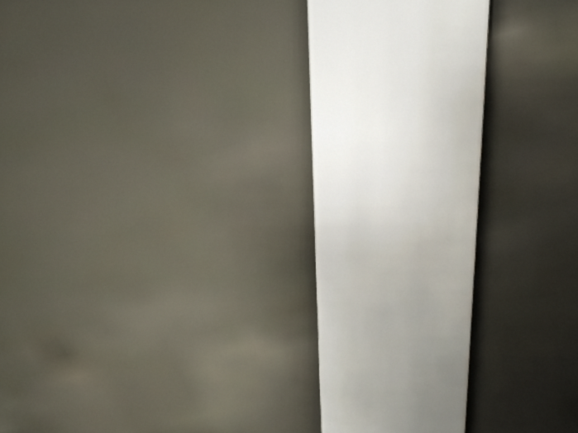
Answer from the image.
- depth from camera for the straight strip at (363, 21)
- 7.3 cm
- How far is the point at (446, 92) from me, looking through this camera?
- 7.5 cm
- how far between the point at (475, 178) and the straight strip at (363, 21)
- 1.6 cm
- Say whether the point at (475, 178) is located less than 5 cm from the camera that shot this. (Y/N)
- N
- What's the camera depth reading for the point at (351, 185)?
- 7.9 cm
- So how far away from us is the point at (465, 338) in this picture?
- 8.5 cm
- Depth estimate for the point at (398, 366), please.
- 8.7 cm
